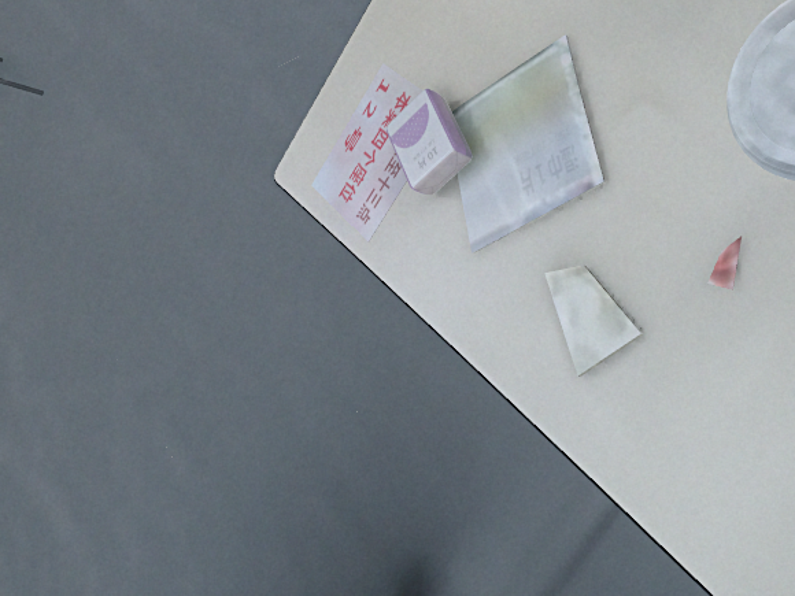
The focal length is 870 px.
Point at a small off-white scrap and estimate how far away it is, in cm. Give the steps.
Pixel: (607, 329)
Edge pixels: (580, 266), (610, 356)
Apparent size = √((610 − 580)² + (356 − 266)²) = 95 px
True size ≈ 6.4 cm
Depth = focal length × true size / apparent size = 870 × 6.4 / 95 = 58.6 cm
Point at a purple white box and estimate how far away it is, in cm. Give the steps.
Pixel: (435, 125)
Edge pixels: (397, 156), (458, 127)
Apparent size = √((458 − 397)² + (156 − 127)²) = 68 px
True size ≈ 5.3 cm
Depth = focal length × true size / apparent size = 870 × 5.3 / 68 = 67.8 cm
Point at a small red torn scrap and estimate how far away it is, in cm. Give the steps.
Pixel: (727, 277)
Edge pixels: (720, 286), (731, 244)
Apparent size = √((731 − 720)² + (286 − 244)²) = 43 px
True size ≈ 2.5 cm
Depth = focal length × true size / apparent size = 870 × 2.5 / 43 = 50.6 cm
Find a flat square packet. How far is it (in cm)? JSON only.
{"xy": [536, 133], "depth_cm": 61.4}
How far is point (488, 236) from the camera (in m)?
0.632
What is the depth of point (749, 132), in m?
0.388
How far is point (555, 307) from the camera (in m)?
0.578
